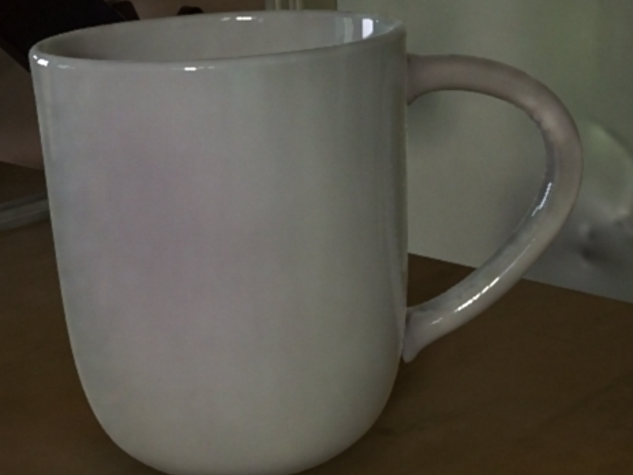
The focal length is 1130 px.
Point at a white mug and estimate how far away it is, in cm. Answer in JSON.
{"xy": [209, 238], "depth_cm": 22.1}
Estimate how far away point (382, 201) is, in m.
0.237
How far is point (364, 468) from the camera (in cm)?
25.4
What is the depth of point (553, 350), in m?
0.311
